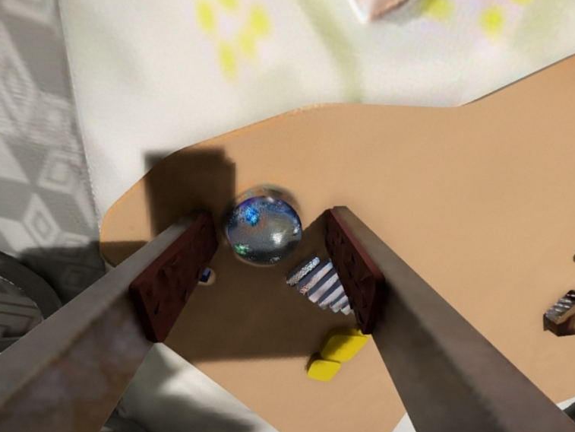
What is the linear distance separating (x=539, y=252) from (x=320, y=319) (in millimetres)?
106

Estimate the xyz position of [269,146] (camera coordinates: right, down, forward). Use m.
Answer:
(-0.006, -0.024, 0.063)

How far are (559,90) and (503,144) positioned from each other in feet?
0.06

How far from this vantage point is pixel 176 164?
2.53 inches

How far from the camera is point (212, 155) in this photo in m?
0.06

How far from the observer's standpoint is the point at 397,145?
0.07 meters

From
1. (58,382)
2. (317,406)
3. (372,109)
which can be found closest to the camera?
(58,382)

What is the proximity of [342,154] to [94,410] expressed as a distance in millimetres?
80

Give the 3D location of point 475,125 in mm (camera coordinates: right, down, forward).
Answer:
(64, -31, 64)

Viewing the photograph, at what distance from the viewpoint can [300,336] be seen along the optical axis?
0.330 ft

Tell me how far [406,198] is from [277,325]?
86 mm

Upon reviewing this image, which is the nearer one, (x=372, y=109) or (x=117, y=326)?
(x=117, y=326)

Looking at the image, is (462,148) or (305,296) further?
(305,296)

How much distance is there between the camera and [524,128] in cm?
6.5

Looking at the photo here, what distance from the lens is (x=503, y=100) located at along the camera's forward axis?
0.06m

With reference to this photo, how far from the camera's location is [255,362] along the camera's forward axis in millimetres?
108

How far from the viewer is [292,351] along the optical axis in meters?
0.10

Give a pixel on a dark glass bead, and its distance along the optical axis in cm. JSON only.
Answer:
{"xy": [264, 239], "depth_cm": 6.3}
